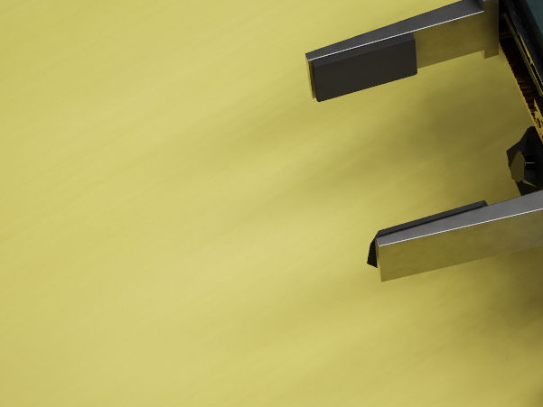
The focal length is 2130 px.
(1) What's the distance from my viewpoint to the point at [45, 217], in cm? Answer in a sentence.
Solution: It's roughly 93.0 cm from the lens.
(2) Estimate the distance from the camera to the point at [518, 51]. Use cm. Answer in a sentence.
Solution: Its depth is about 83.4 cm.
(3) Now find how far the point at [200, 173] is from the point at [536, 400]. Use cm. Answer in a sentence.
Solution: My estimate is 18.3 cm.
(4) Is it the case that the point at [32, 76] is closer to the camera than the point at [489, 55]? (yes/no)
Solution: no
(5) Tell me the distance between the camera and the point at [536, 400]. Use cm. Answer in a sentence.
Solution: I'd say 87.1 cm.
(6) How far does the point at [178, 161] sit from the point at [518, 51], in cm? Answer in a sentence.
Solution: My estimate is 18.3 cm.
